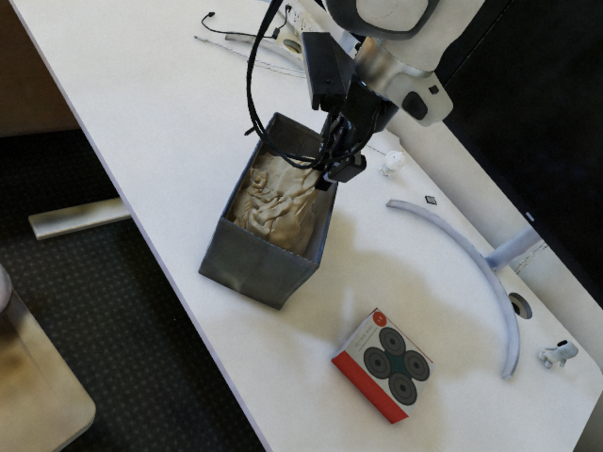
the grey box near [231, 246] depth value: 57 cm.
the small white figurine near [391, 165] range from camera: 96 cm.
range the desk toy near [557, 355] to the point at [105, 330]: 120 cm.
